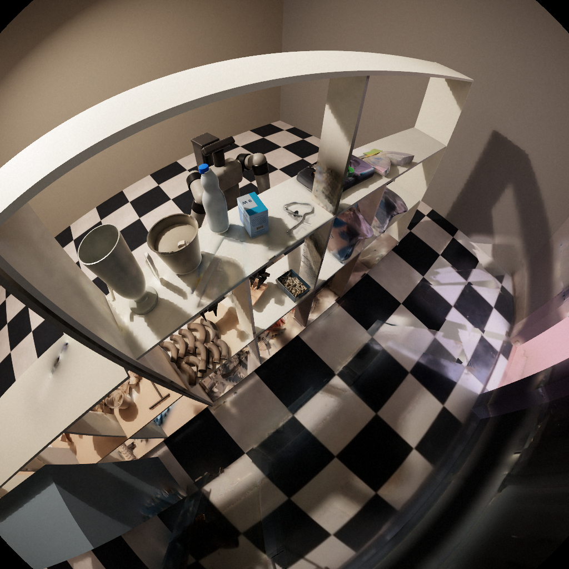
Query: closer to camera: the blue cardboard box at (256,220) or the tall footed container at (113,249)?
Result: The closer one is the tall footed container.
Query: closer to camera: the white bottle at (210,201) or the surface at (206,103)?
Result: The closer one is the surface at (206,103).
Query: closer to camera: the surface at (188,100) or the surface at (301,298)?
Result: The closer one is the surface at (188,100).
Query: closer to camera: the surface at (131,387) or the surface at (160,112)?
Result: The closer one is the surface at (160,112).
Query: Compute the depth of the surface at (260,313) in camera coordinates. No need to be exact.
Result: 54 inches or so.
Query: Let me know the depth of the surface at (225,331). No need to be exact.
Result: Around 51 inches.
